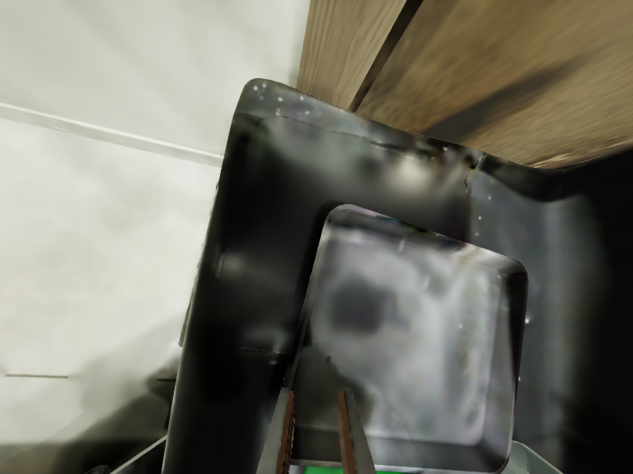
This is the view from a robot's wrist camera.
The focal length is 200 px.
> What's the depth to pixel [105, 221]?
about 53.0 cm
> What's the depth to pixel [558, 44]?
about 26.8 cm
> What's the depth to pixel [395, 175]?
about 20.5 cm
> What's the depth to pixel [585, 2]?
about 22.4 cm
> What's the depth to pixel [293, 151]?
about 18.3 cm
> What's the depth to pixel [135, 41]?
about 25.8 cm
